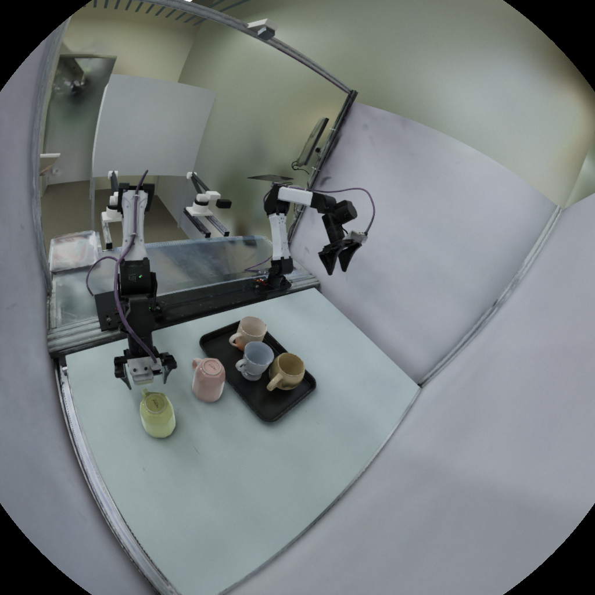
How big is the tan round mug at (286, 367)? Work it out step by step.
Physical size ≈ 11.1 cm
Edge pixels: (284, 389), (289, 352)
Size in pixels = √((289 − 284)² + (389 − 352)²) = 37 px
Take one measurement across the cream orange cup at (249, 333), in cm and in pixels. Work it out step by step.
Physical size ≈ 11.7 cm
Edge pixels: (240, 349), (258, 318)
Size in pixels = √((258 − 240)² + (349 − 318)²) = 36 px
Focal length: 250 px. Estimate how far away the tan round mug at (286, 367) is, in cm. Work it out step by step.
Distance from the camera = focal length × physical size ÷ size in pixels = 250 × 11.1 ÷ 37 = 75.0 cm
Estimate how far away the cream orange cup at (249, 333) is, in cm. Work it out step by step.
Distance from the camera = focal length × physical size ÷ size in pixels = 250 × 11.7 ÷ 36 = 81.2 cm
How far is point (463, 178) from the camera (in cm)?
72.9
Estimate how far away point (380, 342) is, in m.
1.133
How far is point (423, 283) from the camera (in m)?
0.943
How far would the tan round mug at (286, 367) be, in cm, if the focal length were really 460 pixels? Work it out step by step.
Distance from the camera = focal length × physical size ÷ size in pixels = 460 × 11.1 ÷ 37 = 138.0 cm
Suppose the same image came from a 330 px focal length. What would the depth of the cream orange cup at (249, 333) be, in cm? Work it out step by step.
Distance from the camera = focal length × physical size ÷ size in pixels = 330 × 11.7 ÷ 36 = 107.2 cm
